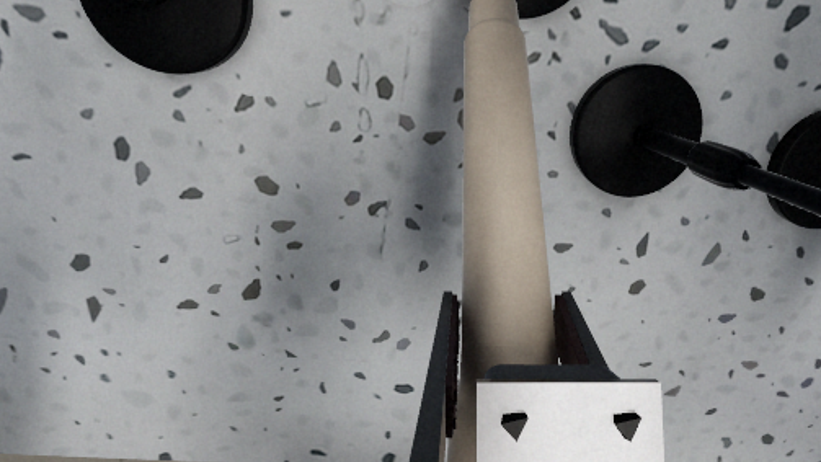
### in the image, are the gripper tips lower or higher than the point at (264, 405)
higher

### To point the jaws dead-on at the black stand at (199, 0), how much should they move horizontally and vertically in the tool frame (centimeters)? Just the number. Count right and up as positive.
[-20.4, 13.6]

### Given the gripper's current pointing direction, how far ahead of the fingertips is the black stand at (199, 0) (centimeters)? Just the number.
18.5

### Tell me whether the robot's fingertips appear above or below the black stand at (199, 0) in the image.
below

